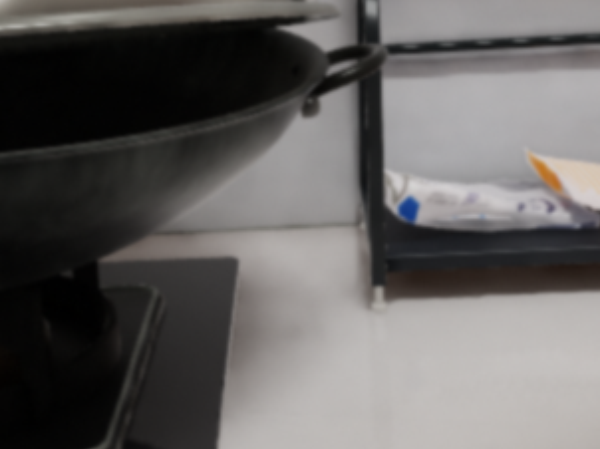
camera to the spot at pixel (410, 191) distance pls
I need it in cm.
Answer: Around 76.5 centimeters
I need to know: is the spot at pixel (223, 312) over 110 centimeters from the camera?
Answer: No
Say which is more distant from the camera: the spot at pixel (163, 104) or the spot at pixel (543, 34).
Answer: The spot at pixel (543, 34)
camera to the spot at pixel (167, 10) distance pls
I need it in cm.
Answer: Around 44.1 centimeters
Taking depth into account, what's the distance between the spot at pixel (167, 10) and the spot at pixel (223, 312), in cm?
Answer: Around 34.9 centimeters
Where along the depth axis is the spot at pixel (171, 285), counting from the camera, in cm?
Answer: Around 81.4 centimeters
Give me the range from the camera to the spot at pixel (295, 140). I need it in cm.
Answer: Around 91.7 centimeters
